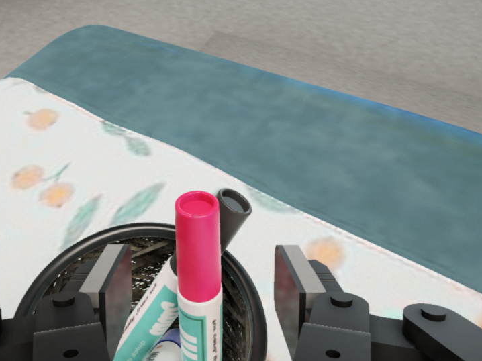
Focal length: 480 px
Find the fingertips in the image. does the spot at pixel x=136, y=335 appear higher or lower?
lower
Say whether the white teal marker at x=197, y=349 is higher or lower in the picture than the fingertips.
lower
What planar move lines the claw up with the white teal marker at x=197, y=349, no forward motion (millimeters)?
2 left / 37 down
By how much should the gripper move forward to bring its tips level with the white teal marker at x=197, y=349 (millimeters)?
22
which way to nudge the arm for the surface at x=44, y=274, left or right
left
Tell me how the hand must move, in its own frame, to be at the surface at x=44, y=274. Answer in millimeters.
59 left / 11 down / 29 forward
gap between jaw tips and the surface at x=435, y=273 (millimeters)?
201
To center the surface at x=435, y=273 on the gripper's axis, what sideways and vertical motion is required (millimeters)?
139 right / 55 down
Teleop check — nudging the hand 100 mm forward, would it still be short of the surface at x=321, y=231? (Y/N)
Y
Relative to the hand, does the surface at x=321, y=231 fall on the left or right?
right
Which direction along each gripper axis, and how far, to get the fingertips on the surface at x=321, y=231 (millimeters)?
76 right / 37 down / 159 forward
